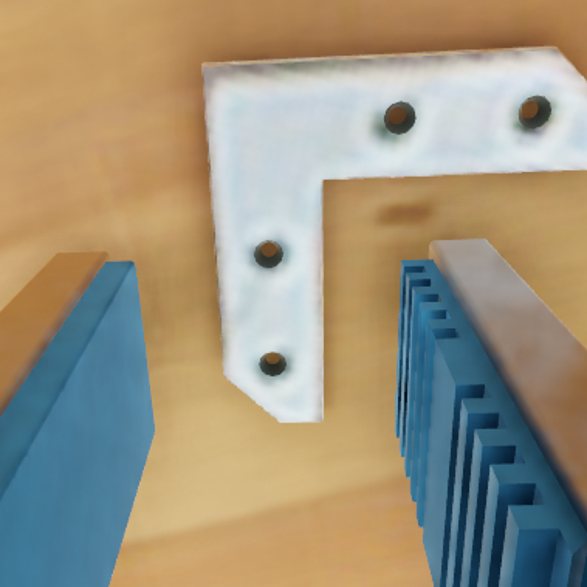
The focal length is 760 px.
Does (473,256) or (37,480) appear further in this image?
(473,256)

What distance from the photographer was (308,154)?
3.51 inches

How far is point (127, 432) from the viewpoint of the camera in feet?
0.241

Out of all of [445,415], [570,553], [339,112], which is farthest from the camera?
[339,112]

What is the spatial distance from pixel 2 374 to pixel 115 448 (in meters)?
0.017

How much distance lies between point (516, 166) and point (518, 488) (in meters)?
0.055

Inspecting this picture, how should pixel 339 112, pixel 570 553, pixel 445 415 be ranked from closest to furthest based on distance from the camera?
pixel 570 553
pixel 445 415
pixel 339 112

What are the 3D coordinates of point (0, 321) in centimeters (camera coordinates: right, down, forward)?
(-2.5, 0.2, 6.3)

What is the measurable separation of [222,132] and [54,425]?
0.047 meters

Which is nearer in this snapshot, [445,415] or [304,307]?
[445,415]

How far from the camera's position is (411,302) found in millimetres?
75

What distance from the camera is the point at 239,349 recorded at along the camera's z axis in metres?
0.097

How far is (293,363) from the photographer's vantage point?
0.098 meters

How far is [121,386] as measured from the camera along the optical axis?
7.2 centimetres

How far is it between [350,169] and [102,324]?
3.7 centimetres

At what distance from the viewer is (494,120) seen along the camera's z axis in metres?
0.088

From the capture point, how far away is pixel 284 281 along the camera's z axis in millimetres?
94

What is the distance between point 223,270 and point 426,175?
26mm

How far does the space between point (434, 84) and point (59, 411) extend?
5.6 centimetres

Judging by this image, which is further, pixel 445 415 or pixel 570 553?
pixel 445 415

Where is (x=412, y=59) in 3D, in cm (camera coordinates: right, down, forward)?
(1.3, -2.5, 8.6)

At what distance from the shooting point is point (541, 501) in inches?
1.63

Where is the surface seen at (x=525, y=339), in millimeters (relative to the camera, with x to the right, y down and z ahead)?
(17, 3, 57)
